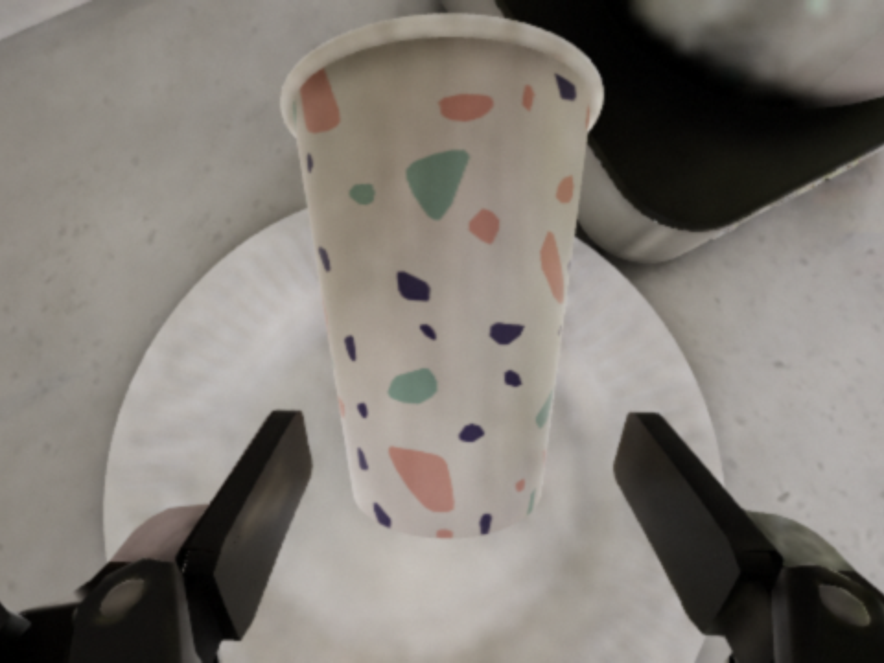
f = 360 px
How wide is the speckled paper cup from the gripper's point of view?
A. 134 mm
B. 30 mm
C. 64 mm
D. 14 mm
Answer: C. 64 mm
How far from the camera would you say the speckled paper cup is?
A. 224 mm
B. 74 mm
C. 128 mm
Answer: B. 74 mm
I need the length of the speckled paper cup.
A. 112 mm
B. 182 mm
Answer: A. 112 mm
